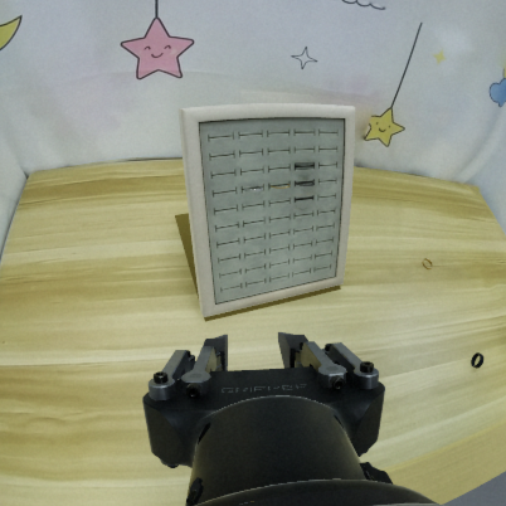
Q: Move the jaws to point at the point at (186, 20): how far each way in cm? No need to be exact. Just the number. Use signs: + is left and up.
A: +8, +38
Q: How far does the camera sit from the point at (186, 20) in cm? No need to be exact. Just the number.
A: 35
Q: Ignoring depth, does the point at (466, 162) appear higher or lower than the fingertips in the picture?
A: higher
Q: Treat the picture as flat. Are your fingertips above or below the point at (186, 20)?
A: below
